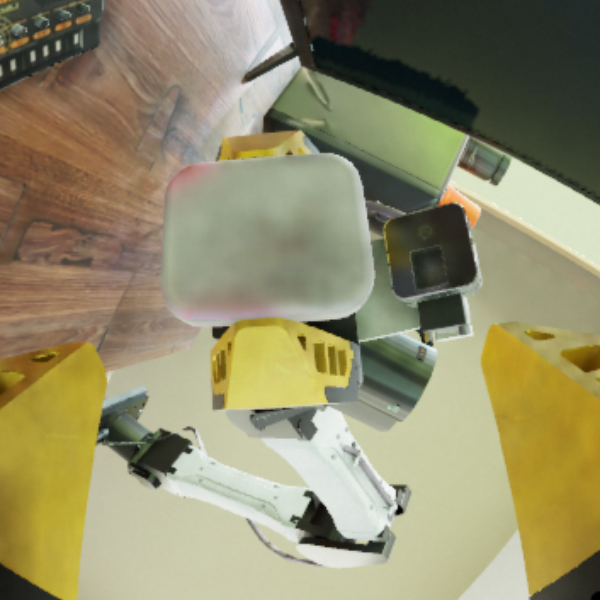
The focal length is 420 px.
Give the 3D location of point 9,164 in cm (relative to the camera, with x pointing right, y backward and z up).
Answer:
(-20.1, -23.3, 8.5)

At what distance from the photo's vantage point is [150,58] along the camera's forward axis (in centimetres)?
29.9

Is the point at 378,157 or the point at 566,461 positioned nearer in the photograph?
the point at 566,461

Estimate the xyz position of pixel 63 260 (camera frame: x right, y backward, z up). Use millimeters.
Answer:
(-217, -348, 29)

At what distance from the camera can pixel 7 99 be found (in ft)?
0.660

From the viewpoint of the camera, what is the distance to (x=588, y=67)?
226 millimetres

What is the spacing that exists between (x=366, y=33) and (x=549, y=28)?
0.183 m

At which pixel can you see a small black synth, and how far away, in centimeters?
(46, 21), 16.8 centimeters

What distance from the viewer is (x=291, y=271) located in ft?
0.397

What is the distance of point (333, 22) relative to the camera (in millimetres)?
345

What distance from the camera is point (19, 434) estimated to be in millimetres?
65

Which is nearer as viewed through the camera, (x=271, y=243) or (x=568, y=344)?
(x=568, y=344)

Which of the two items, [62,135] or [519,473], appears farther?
[62,135]

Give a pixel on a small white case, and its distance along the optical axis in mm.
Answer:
(284, 228), 124 mm

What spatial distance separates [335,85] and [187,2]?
0.308 metres

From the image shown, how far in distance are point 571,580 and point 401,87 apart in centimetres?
46.5

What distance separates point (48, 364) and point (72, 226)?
0.305 metres

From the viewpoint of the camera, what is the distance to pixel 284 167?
0.421 feet

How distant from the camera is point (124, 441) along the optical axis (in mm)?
572
